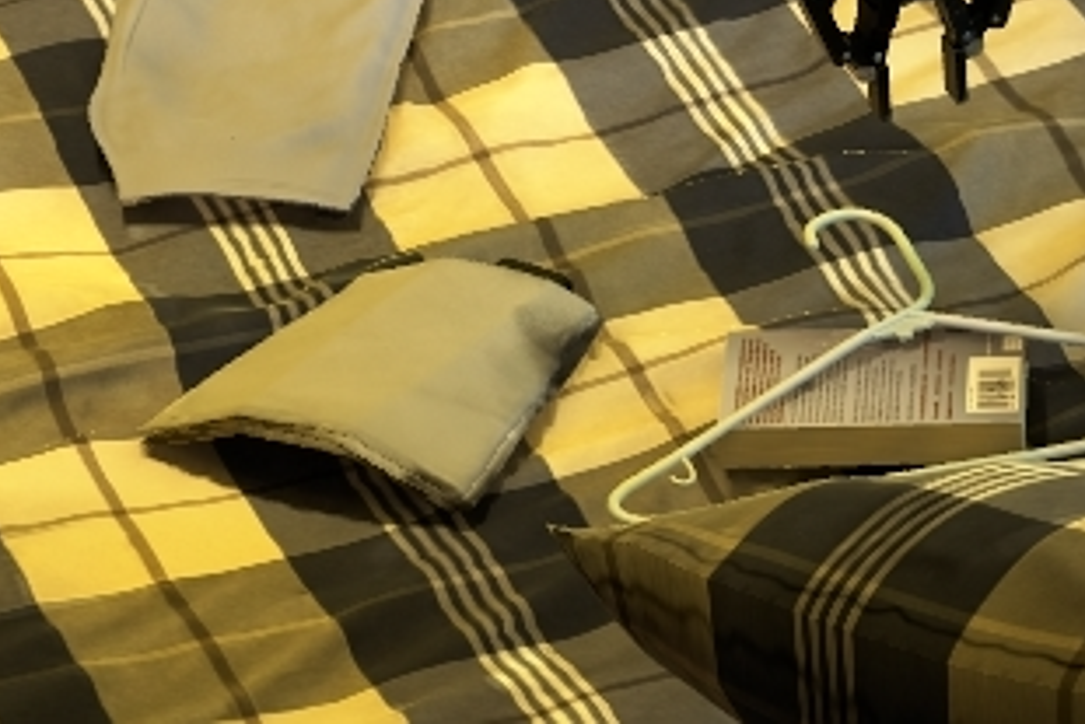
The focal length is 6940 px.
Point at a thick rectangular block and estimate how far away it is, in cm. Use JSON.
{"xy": [866, 400], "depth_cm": 391.2}
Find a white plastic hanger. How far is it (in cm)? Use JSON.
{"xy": [887, 330], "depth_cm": 395.6}
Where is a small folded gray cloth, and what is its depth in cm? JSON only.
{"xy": [439, 396], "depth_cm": 394.5}
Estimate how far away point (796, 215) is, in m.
4.153
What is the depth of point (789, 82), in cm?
429.9
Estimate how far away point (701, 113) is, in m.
4.278
